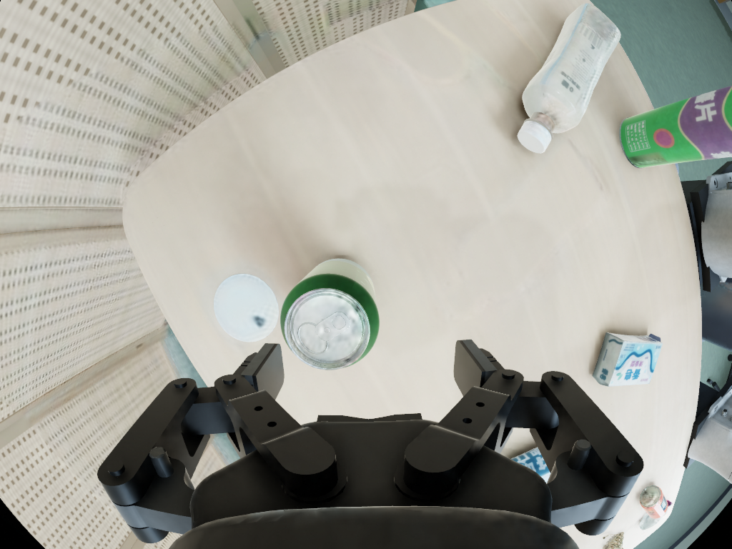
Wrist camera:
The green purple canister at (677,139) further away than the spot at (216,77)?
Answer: no
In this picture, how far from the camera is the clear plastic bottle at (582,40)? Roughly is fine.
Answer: 0.20 metres
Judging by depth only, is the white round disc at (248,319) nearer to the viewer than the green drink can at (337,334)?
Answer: no
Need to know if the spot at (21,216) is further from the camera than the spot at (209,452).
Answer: no
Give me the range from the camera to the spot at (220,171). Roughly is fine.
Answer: 0.28 metres
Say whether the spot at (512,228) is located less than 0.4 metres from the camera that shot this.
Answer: yes
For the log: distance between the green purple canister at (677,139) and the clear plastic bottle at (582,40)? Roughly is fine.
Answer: 0.14 metres
